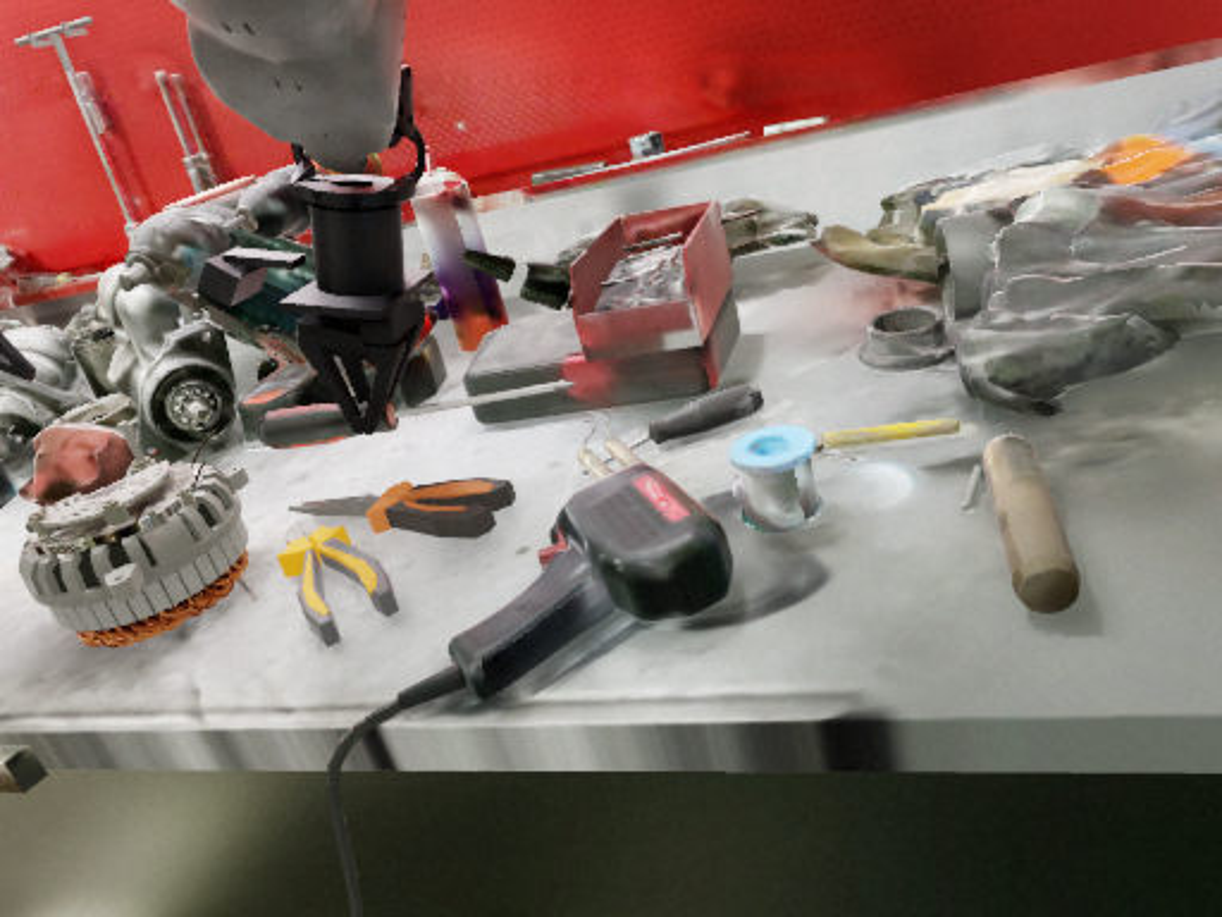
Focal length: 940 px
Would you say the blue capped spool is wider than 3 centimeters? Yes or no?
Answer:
Yes.
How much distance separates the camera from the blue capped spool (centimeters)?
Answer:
51.8 centimeters.
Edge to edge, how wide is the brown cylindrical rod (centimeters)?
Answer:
2.8 centimeters.
